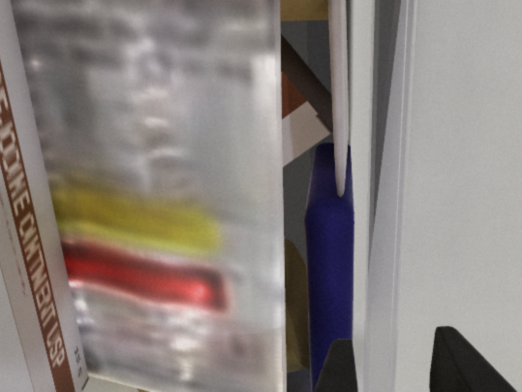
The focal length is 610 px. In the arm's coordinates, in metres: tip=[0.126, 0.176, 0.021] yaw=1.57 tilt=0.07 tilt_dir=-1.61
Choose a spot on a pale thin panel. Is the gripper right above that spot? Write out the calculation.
Pale thin panel: at (336, 54)
Spot straight below the gripper: (382, 154)
Error right in the picture ≈ -0.012 m
Error up in the picture ≈ 0.041 m
Picture right, in the arm's axes = (cos(yaw), sin(yaw)) = (cos(1.57), sin(1.57)) = (0.001, 1.000)
Picture up, in the arm's axes = (-sin(yaw), cos(yaw)) = (-1.000, 0.001)
Move = error right × picture right + error up × picture up = -0.012 × (0.001, 1.000) + 0.041 × (-1.000, 0.001) = (-0.041, -0.012) m
Target = tip + move = (0.126, 0.176) + (-0.041, -0.012) = (0.085, 0.164) m
Distance to move = √((-0.041)² + (-0.012)²) = 0.043 m
Lined up (within 0.02 m)? 0.043 ≥ 0.02, so no
